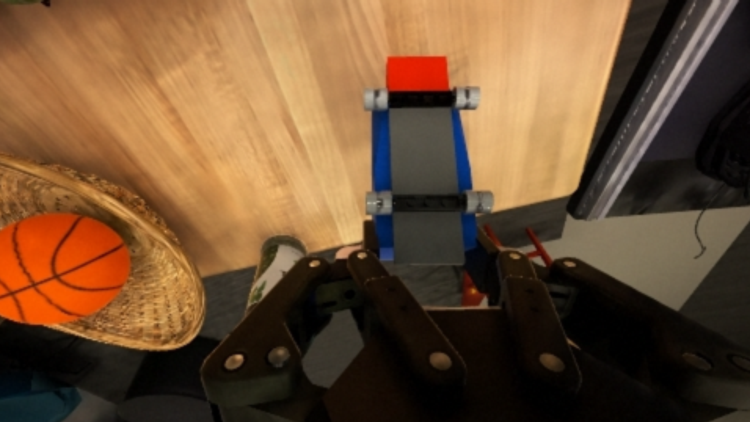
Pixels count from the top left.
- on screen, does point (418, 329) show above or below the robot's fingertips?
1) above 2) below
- 2
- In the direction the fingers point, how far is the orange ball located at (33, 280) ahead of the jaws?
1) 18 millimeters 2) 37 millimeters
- 1
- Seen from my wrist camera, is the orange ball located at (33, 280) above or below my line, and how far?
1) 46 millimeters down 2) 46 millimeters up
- 1
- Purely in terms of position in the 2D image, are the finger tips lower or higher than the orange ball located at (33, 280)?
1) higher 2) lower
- 1
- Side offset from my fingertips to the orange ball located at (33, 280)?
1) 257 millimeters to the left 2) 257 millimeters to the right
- 1
